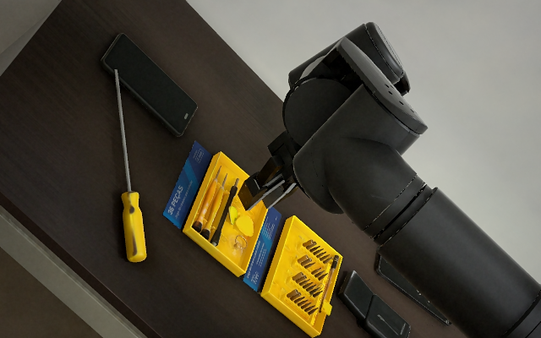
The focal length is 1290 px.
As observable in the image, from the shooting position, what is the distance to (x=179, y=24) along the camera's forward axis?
185.5cm

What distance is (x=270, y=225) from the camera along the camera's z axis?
180.8 centimetres

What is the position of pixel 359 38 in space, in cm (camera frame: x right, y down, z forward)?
(10.2, -14.9, 147.6)

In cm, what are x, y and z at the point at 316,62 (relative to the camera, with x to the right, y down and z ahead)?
(5.1, -11.8, 143.4)

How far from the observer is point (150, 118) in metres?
1.734

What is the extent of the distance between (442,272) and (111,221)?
1.808 ft

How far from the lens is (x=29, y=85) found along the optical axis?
1612mm

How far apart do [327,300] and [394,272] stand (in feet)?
0.605

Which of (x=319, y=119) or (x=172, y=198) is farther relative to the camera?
(x=172, y=198)

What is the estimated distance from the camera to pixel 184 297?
164.4 cm

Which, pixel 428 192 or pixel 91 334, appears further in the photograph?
pixel 91 334

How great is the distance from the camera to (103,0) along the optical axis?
1767 millimetres

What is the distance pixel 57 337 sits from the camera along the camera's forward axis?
241.4 cm

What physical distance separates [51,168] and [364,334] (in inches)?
21.24

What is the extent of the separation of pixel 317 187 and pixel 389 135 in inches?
3.37

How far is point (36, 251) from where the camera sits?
7.815 ft
